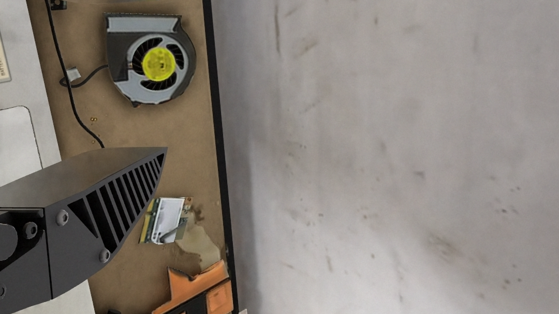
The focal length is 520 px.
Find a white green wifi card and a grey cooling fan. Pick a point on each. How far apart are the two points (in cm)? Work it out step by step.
White green wifi card: pixel (165, 209), depth ~ 30.0 cm
Grey cooling fan: pixel (143, 61), depth ~ 27.4 cm
Offset in the image plane ~ 8.3 cm
Depth offset = 30.0 - 27.4 = 2.6 cm
Total distance = sqrt(offset in the image plane**2 + depth offset**2) = sqrt(8.3**2 + 2.6**2) = 8.7 cm
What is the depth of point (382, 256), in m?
0.26
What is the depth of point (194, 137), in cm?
30.9
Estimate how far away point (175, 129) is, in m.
0.30
